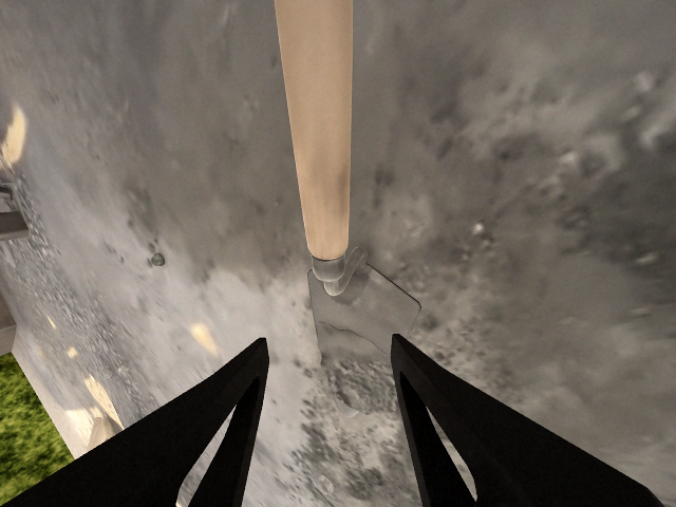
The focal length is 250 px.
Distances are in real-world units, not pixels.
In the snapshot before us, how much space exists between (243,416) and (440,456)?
2.63 inches

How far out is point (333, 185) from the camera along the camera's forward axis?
0.423 feet

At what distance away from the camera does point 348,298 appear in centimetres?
24.3

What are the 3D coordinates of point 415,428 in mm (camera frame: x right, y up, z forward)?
(26, -60, 87)

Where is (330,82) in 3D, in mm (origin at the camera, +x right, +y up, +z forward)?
(-3, 71, 106)

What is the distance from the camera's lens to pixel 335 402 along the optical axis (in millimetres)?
295

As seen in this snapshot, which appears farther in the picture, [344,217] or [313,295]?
[313,295]

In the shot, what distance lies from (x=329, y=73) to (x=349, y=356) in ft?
0.77

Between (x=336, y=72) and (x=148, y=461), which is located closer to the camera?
(x=148, y=461)

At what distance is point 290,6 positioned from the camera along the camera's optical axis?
9.4 centimetres

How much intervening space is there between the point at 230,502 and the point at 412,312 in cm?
17.1

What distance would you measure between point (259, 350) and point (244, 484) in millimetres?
41

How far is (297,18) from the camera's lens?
3.75 inches

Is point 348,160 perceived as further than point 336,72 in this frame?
Yes

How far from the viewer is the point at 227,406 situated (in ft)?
0.23

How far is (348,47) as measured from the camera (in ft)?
0.34

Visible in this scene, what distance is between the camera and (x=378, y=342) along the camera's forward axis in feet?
0.79
